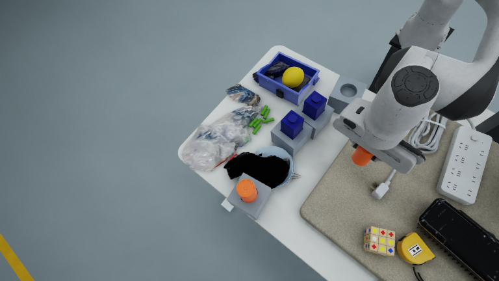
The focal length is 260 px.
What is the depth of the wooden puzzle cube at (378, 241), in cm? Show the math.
Physical size ≈ 5.9 cm
Opposite edges: (378, 253), (380, 228)
Size in the image = √((380 - 378)² + (253 - 228)²) = 25 px
Distance from the camera = focal length · physical size / size in the image = 260 · 5.9 / 25 = 61.4 cm
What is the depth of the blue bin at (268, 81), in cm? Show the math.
Physical size ≈ 17.7 cm
Opposite edges: (265, 65), (309, 88)
Size in the image = √((309 - 265)² + (88 - 65)²) = 50 px
Distance from the camera = focal length · physical size / size in the image = 260 · 17.7 / 50 = 92.0 cm
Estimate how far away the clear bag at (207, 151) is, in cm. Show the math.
Physical size ≈ 14.4 cm
Opposite edges: (197, 169), (219, 133)
Size in the image = √((219 - 197)² + (169 - 133)²) = 42 px
Distance from the camera = focal length · physical size / size in the image = 260 · 14.4 / 42 = 89.1 cm
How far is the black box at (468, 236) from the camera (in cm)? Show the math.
Physical size ≈ 10.3 cm
Opposite edges: (451, 256), (479, 225)
Size in the image = √((479 - 451)² + (256 - 225)²) = 42 px
Distance from the camera = focal length · physical size / size in the image = 260 · 10.3 / 42 = 63.8 cm
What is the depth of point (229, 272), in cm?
138.8
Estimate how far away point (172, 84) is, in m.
1.935
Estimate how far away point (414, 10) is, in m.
1.980
